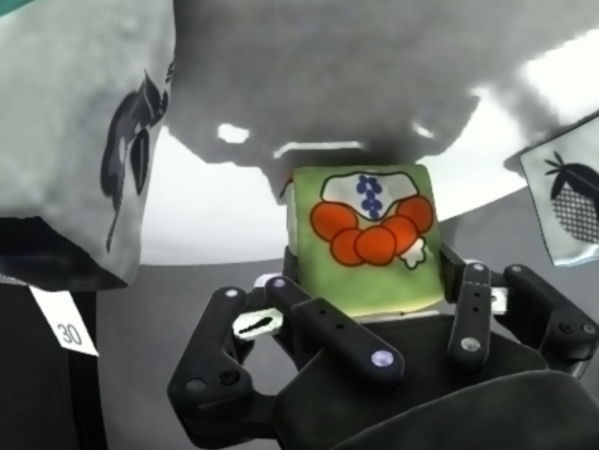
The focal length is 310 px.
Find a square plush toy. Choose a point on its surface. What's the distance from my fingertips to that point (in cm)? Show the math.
Where the fingertips would meet: pixel (362, 250), depth ≈ 17.2 cm
Square plush toy: pixel (339, 238), depth ≈ 14.6 cm
Forward = object depth - fingertip depth = 14.6 - 17.2 = -2.6 cm
Right of the fingertips ≈ -1.6 cm
Down from the fingertips ≈ -0.9 cm
Distance = √(forward² + right² + down²) = √((-2.6)² + (-1.6)² + (-0.9)²) = 3.2 cm
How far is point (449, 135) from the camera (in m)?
0.158
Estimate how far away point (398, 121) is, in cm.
14.6
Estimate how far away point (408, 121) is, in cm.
14.6
